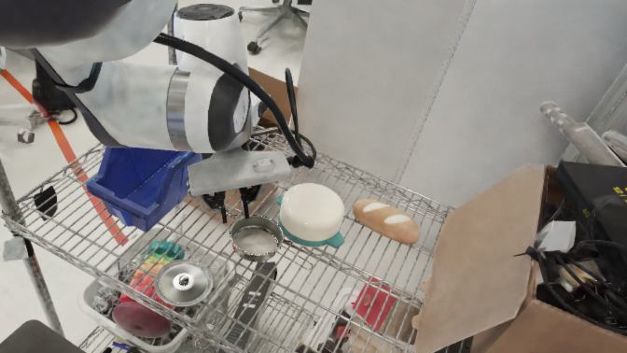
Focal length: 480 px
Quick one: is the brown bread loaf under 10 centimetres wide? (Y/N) Y
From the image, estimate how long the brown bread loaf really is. About 13.7 centimetres.
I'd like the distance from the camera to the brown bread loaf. It's 91.8 centimetres away.
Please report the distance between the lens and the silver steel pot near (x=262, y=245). I'd estimate 89.2 centimetres.
